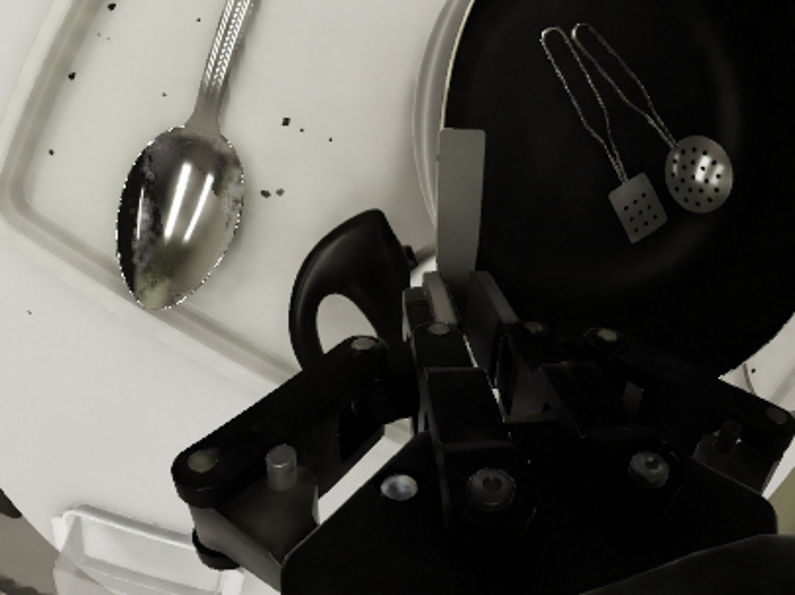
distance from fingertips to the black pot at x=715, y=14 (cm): 25.9
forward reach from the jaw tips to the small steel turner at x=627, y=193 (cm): 12.7
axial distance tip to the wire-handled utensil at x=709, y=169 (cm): 12.6
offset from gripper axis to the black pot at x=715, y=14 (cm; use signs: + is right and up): 19.0, 12.6
